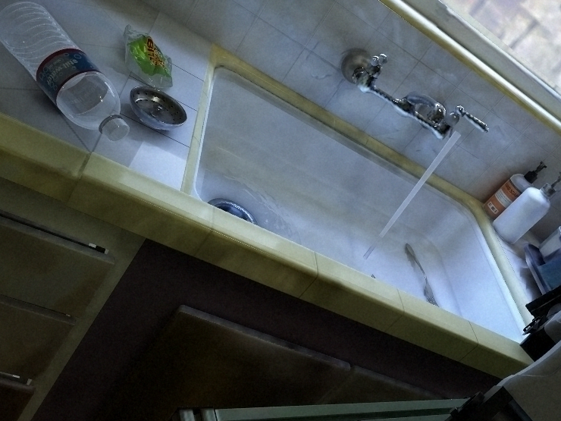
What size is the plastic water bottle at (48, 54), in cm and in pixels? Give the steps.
Real size ≈ 18.7 cm
Opposite edges: (5, 6), (108, 121)
Size in pixels = √((108 − 5)² + (121 − 6)²) = 154 px
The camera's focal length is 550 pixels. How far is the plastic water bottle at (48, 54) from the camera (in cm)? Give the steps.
Depth = focal length × real size ÷ size in pixels = 550 × 18.7 ÷ 154 = 66.8 cm
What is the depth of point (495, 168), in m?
1.379
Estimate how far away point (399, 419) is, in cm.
70.6
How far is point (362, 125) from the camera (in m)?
1.256
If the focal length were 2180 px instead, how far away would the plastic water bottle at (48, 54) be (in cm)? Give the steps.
Depth = focal length × real size ÷ size in pixels = 2180 × 18.7 ÷ 154 = 264.7 cm
